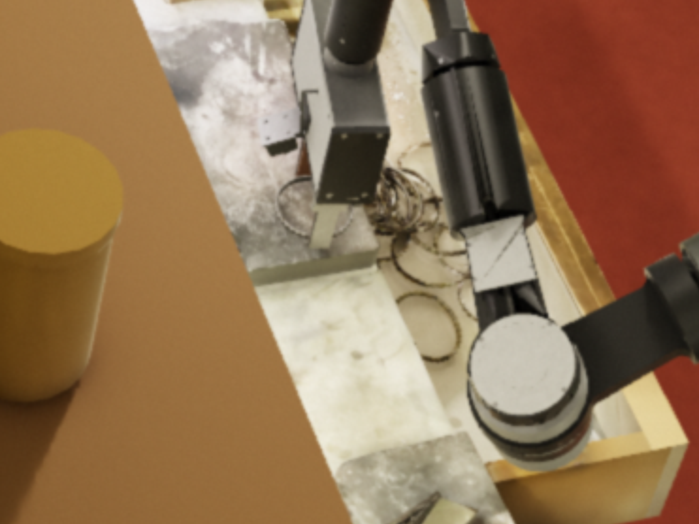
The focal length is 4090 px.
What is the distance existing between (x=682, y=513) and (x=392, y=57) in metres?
0.464

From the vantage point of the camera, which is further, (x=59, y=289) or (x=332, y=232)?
(x=332, y=232)

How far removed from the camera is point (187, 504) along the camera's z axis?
2172mm

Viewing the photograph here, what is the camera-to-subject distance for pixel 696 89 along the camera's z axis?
3.813 m

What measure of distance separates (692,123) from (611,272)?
0.207m

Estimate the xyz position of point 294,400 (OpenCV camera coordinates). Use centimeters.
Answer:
(-3.0, 7.5, 222.7)

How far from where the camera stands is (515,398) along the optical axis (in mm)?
2822

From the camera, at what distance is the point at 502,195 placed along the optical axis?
285.0 cm

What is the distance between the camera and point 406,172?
3416 mm

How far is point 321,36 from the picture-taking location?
304.5cm

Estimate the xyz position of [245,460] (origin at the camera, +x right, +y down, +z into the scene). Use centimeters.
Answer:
(-5.6, 10.7, 219.6)

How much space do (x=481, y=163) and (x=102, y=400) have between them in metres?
0.704

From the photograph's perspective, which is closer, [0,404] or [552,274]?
[0,404]

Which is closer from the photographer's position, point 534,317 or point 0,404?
point 0,404

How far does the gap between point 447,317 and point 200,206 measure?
3.482ft

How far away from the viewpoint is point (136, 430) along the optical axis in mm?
2197

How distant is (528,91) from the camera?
3.776 meters
